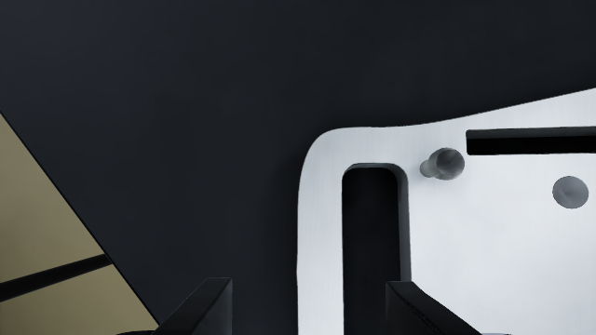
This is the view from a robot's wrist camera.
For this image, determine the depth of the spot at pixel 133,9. 18cm
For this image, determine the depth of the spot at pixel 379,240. 15cm
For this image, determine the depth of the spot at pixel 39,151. 18cm
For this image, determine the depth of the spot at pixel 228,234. 16cm
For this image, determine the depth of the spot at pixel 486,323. 12cm
